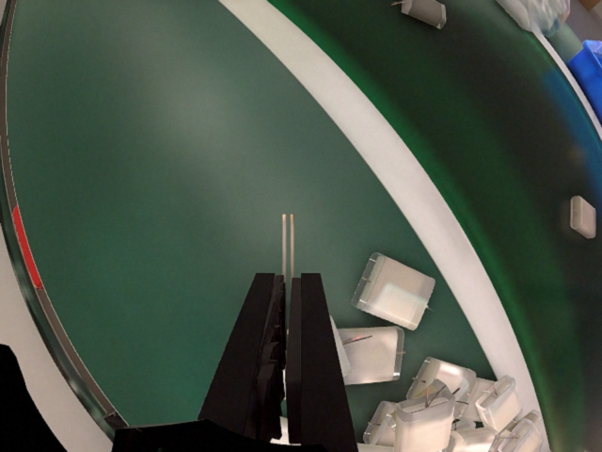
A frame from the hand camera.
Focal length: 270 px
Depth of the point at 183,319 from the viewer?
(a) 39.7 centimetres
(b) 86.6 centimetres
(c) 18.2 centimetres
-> c
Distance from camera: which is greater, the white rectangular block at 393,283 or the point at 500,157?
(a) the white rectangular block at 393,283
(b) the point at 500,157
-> b
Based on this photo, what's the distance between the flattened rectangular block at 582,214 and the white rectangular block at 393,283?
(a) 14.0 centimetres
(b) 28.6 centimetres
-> b
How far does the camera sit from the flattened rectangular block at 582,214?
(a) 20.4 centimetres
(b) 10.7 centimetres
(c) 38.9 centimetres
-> a
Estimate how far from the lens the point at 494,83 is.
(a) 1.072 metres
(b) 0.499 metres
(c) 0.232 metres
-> c
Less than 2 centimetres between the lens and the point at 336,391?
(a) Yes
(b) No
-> b
